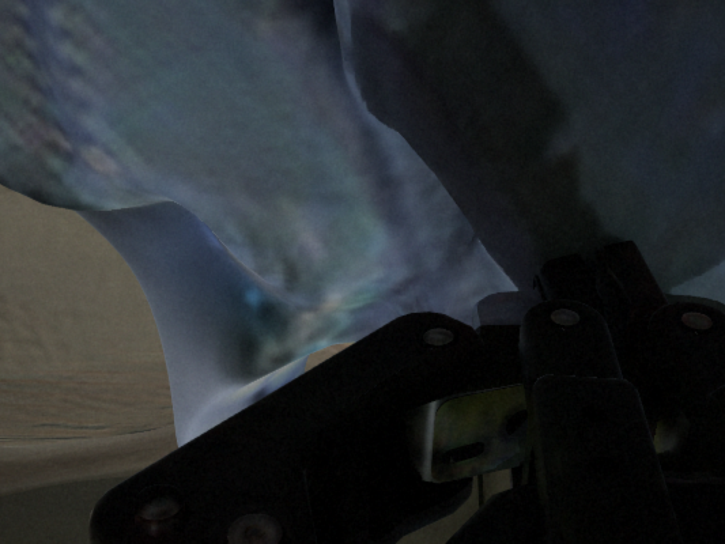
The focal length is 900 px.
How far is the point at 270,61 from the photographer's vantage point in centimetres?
15.7

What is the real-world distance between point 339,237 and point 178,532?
0.331ft

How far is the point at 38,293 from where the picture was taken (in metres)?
0.51

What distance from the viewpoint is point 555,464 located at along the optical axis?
8.9 cm

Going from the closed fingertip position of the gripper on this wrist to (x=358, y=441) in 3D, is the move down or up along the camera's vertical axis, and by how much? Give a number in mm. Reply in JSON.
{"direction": "down", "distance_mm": 21}

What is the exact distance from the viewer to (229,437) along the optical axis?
9.9cm

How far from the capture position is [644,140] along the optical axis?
15.1 centimetres

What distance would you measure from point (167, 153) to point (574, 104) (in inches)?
2.84

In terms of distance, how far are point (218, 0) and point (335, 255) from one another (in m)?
0.06

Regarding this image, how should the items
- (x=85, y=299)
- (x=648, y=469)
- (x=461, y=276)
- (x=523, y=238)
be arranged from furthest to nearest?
1. (x=85, y=299)
2. (x=461, y=276)
3. (x=523, y=238)
4. (x=648, y=469)

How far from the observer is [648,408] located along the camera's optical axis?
0.427 feet

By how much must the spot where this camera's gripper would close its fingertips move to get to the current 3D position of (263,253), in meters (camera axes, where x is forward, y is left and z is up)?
(0.006, 0.059, 0.003)

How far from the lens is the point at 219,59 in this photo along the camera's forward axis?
0.16 m

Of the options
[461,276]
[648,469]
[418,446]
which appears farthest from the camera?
[461,276]

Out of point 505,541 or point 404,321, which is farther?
point 404,321

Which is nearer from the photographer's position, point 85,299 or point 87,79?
point 87,79

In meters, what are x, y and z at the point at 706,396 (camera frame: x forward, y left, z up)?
(0.108, -0.041, -0.015)

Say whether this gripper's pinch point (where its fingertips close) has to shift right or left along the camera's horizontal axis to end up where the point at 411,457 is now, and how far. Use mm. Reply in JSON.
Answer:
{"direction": "left", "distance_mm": 32}

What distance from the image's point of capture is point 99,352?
0.56 m

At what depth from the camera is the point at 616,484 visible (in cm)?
8.6

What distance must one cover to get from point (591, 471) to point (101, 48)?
0.367ft

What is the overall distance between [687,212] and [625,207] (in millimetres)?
14

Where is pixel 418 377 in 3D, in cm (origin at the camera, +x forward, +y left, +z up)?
(11.3, -0.7, -1.3)

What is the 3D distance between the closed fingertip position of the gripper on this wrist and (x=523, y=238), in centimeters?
2.8

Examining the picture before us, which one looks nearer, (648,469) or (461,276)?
(648,469)

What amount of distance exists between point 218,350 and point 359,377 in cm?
11.3

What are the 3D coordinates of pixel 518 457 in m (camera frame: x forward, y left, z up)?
(0.128, -0.022, -0.026)
